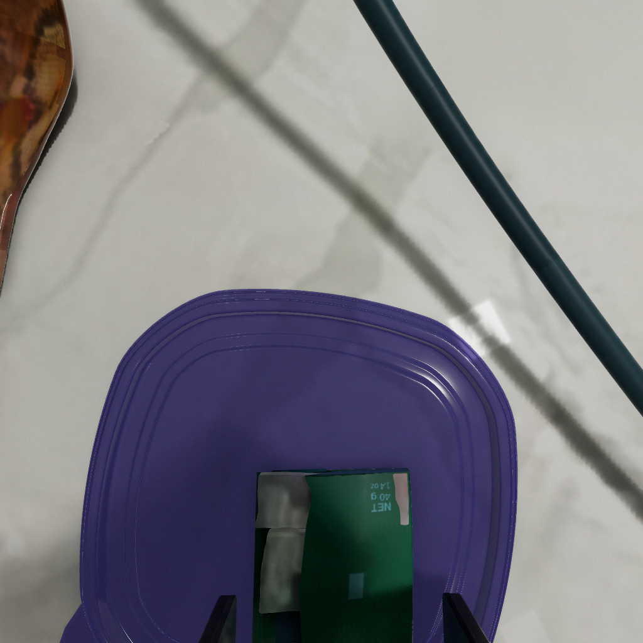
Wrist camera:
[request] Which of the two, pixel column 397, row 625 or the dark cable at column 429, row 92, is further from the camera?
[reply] pixel column 397, row 625
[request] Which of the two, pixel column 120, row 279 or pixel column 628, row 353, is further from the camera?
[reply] pixel column 120, row 279
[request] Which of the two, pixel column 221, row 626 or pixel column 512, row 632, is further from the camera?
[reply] pixel column 512, row 632
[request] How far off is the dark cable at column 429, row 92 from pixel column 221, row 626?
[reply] 17 cm
